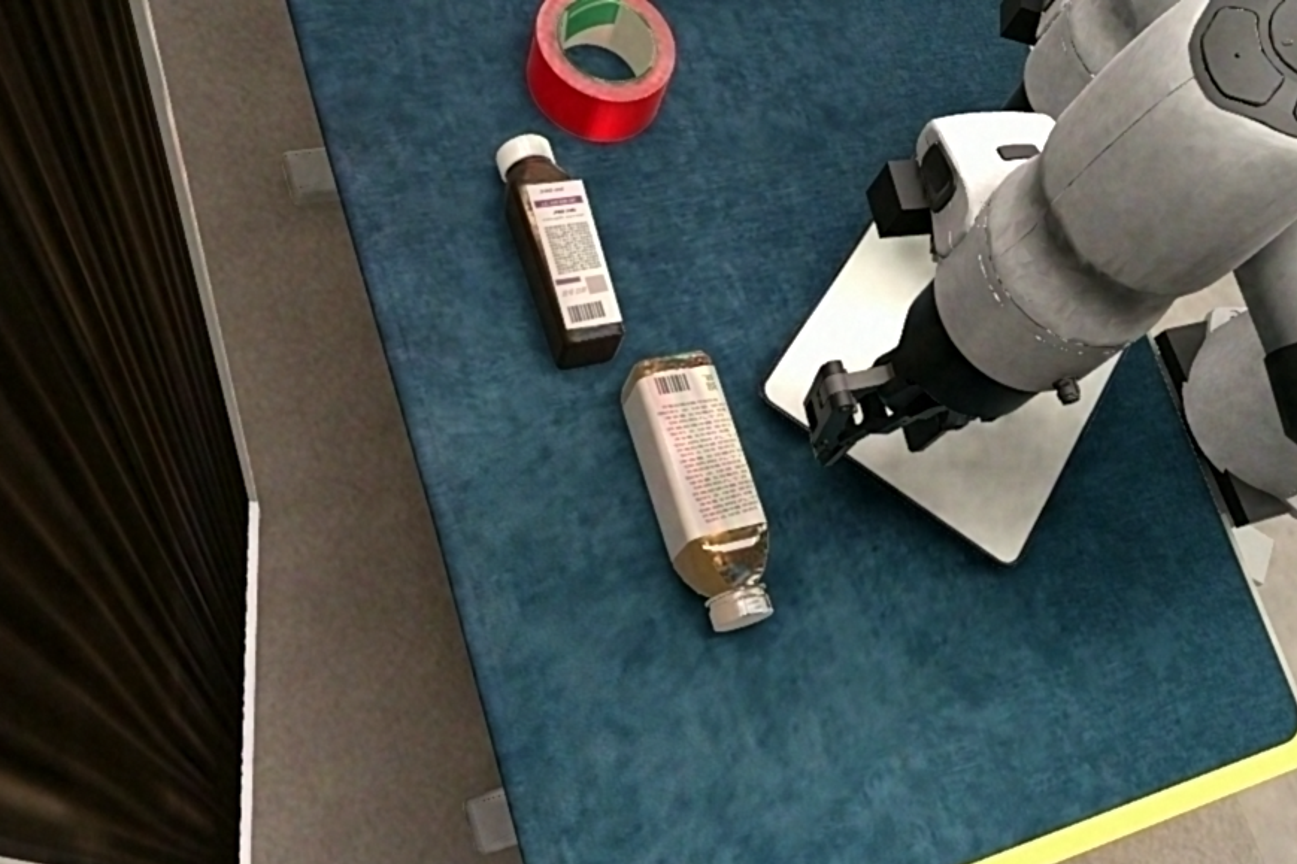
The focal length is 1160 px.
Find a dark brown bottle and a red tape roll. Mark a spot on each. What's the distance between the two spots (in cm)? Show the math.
Dark brown bottle: at (581, 326), depth ≈ 76.4 cm
Red tape roll: at (636, 96), depth ≈ 82.5 cm
Gap across the image ≈ 18.0 cm
Depth gap = 82.5 - 76.4 = 6.1 cm
Total distance = sqrt(gap across the image^2 + depth gap^2) = sqrt(18.0^2 + 6.1^2) = 19.0 cm
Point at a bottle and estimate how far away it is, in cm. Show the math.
Location: (699, 518)
Edge pixels: (657, 358), (734, 589)
Size in pixels = sqrt((734 - 657)^2 + (589 - 358)^2) = 243 px
Physical size ≈ 16.0 cm
Depth = focal length * physical size / size in pixels = 1160 * 16.0 / 243 = 76.4 cm
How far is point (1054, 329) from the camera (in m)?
0.47
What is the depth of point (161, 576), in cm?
73.9
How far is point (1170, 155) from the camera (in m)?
0.38
